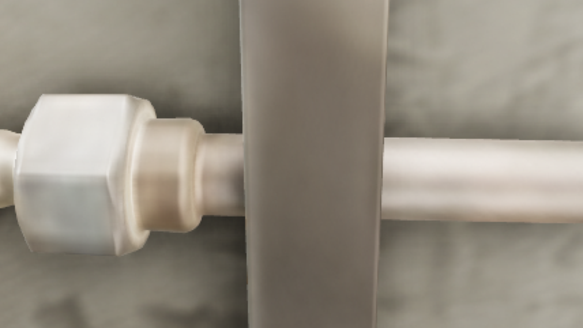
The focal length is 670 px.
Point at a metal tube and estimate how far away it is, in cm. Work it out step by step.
Location: (94, 183)
Endpoints: (49, 93), (49, 253)
Size in the image = 253 − 93 = 160 px
Actual size ≈ 2.4 cm
Depth = focal length × actual size ÷ size in the image = 670 × 2.4 ÷ 160 = 10.1 cm
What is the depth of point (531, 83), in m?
0.119
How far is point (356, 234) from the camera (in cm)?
10.1
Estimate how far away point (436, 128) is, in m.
0.121
